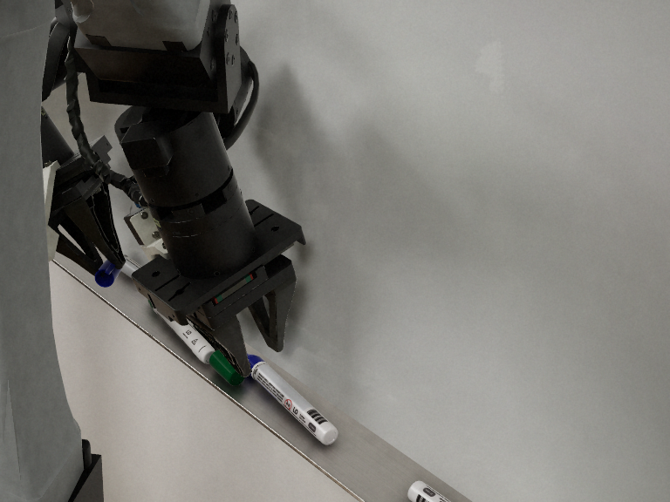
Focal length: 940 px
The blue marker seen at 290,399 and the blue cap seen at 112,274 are 20.4 cm apart.
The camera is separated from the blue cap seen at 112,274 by 78.1 cm.
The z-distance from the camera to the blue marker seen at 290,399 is 67.9 cm.
